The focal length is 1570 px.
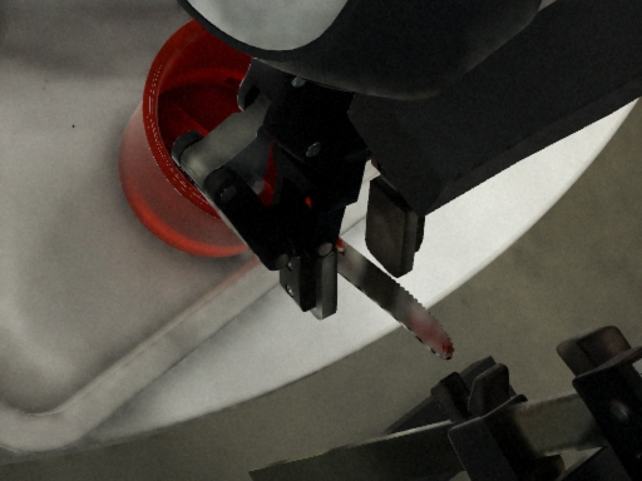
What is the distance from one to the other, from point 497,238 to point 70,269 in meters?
0.201

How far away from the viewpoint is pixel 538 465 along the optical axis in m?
0.529

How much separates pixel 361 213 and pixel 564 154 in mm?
129

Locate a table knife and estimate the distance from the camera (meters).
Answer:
(354,262), 0.579 meters

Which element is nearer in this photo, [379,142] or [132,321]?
[379,142]

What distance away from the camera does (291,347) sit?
2.240 feet

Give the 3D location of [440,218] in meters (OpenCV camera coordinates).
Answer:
(0.055, -0.010, 0.721)

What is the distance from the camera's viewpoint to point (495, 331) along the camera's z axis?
5.029 feet

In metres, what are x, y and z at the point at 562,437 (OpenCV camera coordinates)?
(0.077, 0.063, 0.497)

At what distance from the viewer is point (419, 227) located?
57.3 centimetres

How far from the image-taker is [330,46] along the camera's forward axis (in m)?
0.274

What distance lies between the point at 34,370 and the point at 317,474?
14.4 centimetres

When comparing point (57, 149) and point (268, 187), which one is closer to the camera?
point (268, 187)

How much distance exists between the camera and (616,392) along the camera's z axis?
455 millimetres

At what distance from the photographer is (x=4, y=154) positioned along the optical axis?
656mm

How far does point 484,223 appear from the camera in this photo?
2.388 ft

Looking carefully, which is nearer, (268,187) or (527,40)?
(527,40)

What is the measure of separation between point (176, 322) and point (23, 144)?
100mm
